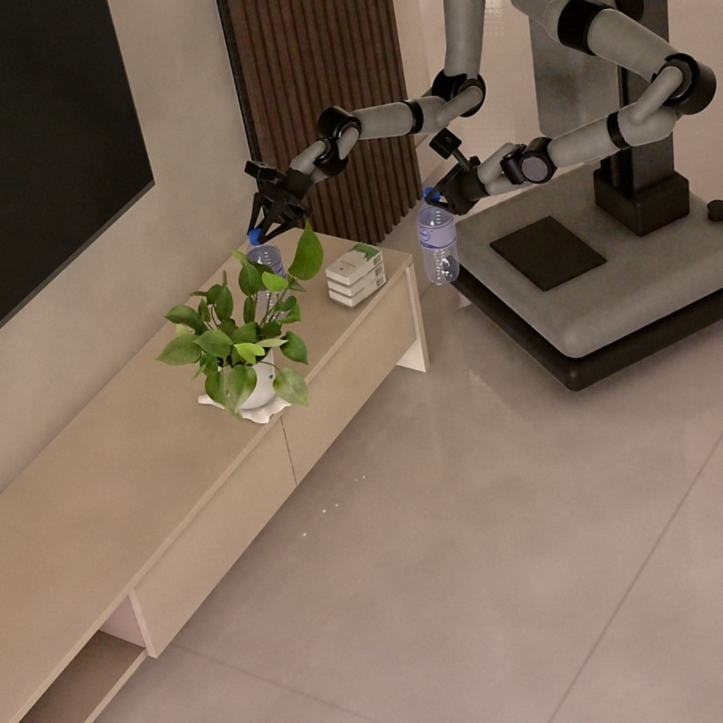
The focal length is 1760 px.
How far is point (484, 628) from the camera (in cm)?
302.3
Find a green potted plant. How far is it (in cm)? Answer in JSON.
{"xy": [249, 344], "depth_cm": 289.4}
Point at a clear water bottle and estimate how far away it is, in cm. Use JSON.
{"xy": [444, 260], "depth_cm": 322.4}
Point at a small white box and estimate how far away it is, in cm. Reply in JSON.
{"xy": [345, 301], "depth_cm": 329.1}
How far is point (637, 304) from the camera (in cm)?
335.2
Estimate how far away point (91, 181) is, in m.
2.901
